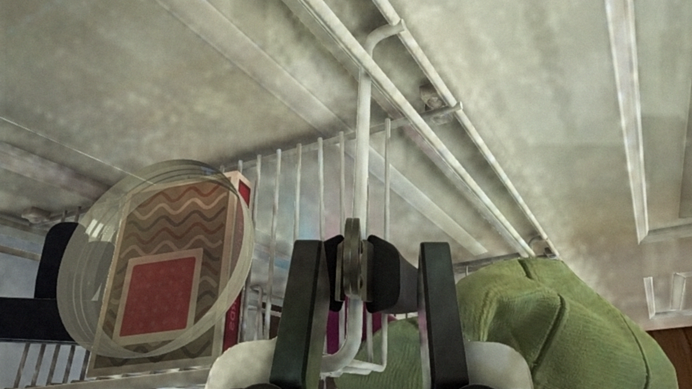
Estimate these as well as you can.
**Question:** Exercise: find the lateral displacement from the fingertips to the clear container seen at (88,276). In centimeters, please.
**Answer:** 14.2 left

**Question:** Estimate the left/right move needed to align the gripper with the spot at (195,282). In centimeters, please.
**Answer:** 8.5 left

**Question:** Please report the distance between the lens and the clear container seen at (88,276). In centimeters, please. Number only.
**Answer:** 24.8

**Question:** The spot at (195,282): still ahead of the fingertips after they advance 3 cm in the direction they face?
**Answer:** Yes.

